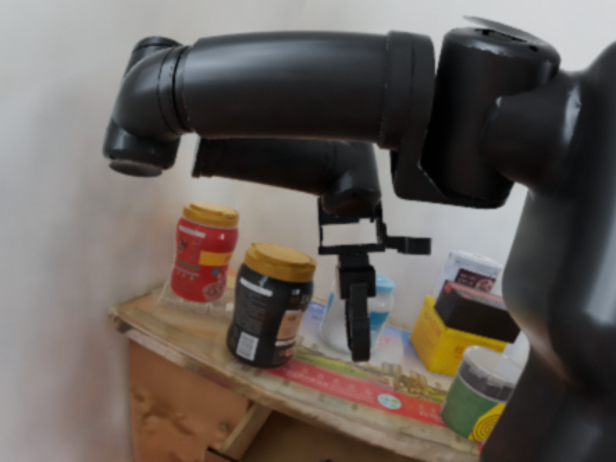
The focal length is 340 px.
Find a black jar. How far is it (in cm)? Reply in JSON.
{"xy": [263, 301], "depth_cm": 52.5}
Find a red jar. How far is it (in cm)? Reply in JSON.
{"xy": [210, 267], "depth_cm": 65.5}
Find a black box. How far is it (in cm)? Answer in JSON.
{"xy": [454, 319], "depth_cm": 69.8}
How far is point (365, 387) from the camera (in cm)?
61.4
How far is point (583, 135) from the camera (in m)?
0.152
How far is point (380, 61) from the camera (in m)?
0.179
